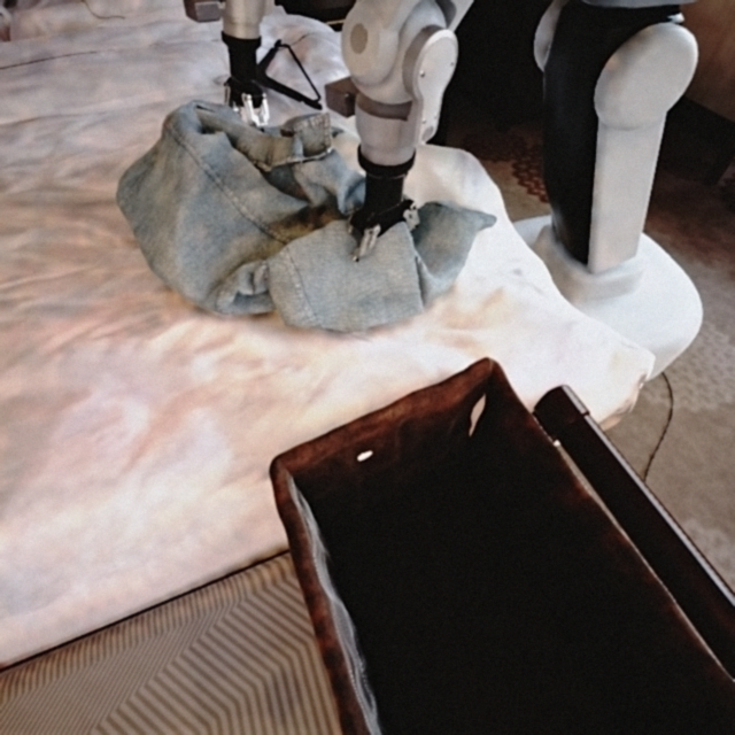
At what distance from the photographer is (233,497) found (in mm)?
472

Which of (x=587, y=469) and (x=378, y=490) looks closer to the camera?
(x=587, y=469)

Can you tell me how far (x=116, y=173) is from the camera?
0.850m

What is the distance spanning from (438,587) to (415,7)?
621 mm

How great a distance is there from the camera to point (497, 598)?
553mm

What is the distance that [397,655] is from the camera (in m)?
0.520

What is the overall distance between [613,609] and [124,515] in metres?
0.504

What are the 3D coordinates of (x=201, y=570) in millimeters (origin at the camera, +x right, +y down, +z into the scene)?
(-204, 249, 540)

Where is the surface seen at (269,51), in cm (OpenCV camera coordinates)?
(-26.7, -85.9, 119.3)

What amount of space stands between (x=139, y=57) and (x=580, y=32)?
1.005 meters

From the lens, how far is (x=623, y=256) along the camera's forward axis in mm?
1025

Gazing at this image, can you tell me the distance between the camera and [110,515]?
0.457 m

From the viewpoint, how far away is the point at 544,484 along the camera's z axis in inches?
18.56

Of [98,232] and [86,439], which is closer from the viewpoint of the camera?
[86,439]

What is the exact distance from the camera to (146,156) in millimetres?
720

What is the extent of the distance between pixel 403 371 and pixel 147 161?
556mm

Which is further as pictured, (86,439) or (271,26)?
(271,26)
